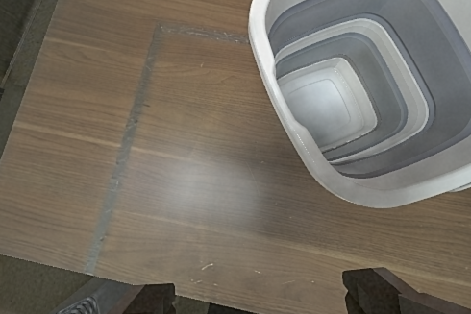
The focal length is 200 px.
up or down in the picture so the gripper points at the open bucket at pixel (403, 36)
1: down
2: up
=> 2
How far should the hand move laterally to line up with the open bucket at pixel (403, 36)?
1: left 19.9 centimetres
2: right 19.9 centimetres
=> 2
Say whether point (286, 152) is less than 10 centimetres from the pincer tips.
1: Yes
2: No
=> 2
